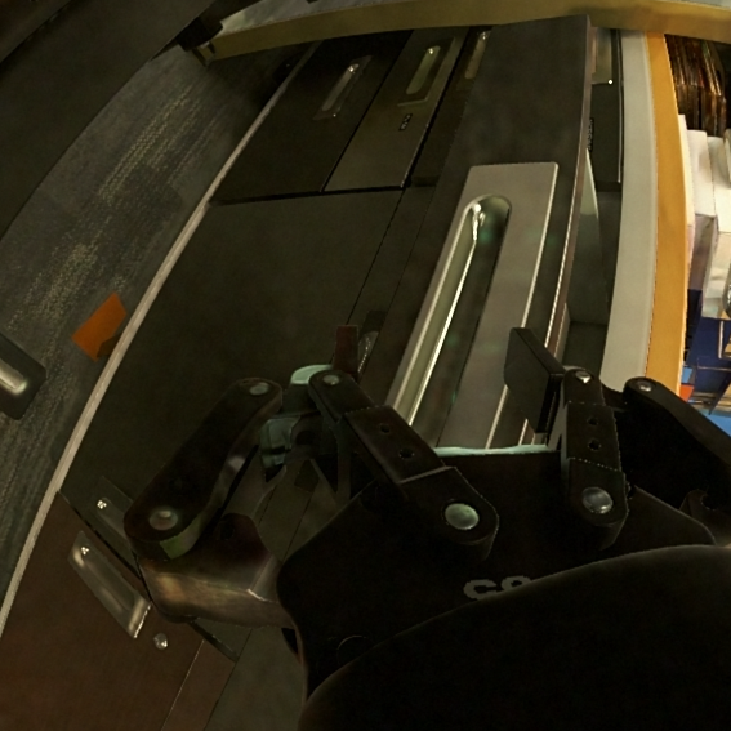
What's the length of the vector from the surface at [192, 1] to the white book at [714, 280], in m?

Roughly 0.677 meters.

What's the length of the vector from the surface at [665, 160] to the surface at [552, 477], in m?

Roughly 0.498 meters.

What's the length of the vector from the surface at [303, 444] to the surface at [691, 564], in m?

Roughly 0.095 meters.

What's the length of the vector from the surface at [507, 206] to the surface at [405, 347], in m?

Roughly 0.093 meters.

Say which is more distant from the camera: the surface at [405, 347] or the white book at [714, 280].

The white book at [714, 280].

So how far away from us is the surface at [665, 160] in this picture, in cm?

Roughly 41.6 centimeters.

